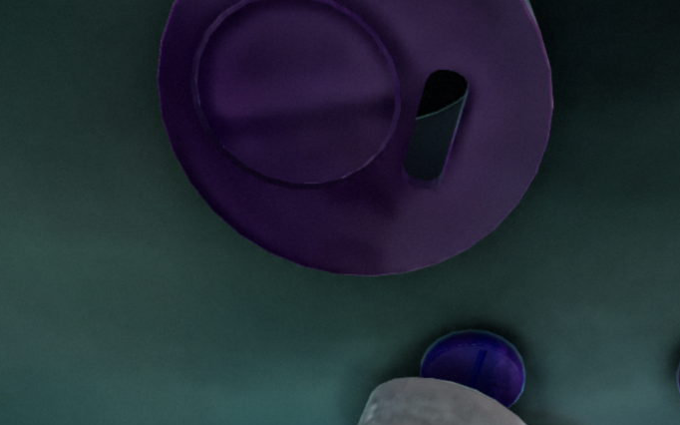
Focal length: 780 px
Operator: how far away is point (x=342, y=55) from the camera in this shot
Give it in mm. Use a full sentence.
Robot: Point (x=342, y=55) has a depth from the camera of 53 millimetres.
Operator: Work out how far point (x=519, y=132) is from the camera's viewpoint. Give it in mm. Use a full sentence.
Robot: In this image, the depth of point (x=519, y=132) is roughly 54 millimetres.
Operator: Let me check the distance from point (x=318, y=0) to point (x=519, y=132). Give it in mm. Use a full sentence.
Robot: The segment joining point (x=318, y=0) and point (x=519, y=132) has a length of 16 millimetres.
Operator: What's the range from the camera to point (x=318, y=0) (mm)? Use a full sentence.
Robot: From the lens, point (x=318, y=0) is about 52 millimetres away.
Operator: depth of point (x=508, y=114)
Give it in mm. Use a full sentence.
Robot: Point (x=508, y=114) appears at a camera distance of 53 millimetres.
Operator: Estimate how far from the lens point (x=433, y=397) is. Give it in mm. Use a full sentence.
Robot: In camera coordinates, point (x=433, y=397) has a depth of 91 millimetres.
